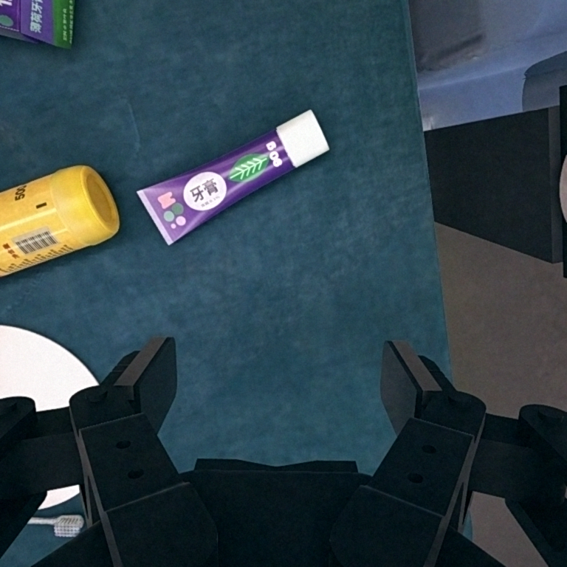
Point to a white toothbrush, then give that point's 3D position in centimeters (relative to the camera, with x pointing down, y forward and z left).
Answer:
(64, 526), at (24.8, 45.7, 22.3)

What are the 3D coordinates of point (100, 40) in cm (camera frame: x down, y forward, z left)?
(-19.3, 35.6, 14.6)

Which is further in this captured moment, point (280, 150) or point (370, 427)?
point (370, 427)

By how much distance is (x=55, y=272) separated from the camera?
403 millimetres

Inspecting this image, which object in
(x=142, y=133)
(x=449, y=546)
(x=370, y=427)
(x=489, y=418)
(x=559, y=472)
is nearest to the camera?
(x=449, y=546)

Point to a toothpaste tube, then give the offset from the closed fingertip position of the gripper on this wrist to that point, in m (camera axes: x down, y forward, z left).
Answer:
(262, 157), offset (-0.126, 0.198, 0.015)

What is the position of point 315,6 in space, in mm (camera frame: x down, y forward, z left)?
(-220, 355, -25)

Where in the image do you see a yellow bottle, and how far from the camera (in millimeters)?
(67,194), 328 millimeters

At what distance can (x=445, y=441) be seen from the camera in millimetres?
82

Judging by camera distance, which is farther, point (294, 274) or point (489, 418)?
point (294, 274)

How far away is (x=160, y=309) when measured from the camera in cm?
41.6

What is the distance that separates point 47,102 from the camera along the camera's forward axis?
366 mm

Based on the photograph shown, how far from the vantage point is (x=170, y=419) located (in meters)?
0.45

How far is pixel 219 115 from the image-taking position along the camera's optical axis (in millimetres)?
374

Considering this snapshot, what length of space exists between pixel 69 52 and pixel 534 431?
407 mm

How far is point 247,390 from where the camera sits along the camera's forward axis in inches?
17.39

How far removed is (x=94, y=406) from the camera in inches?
4.00

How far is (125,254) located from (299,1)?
25.5 centimetres

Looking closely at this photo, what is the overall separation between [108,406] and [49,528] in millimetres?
487
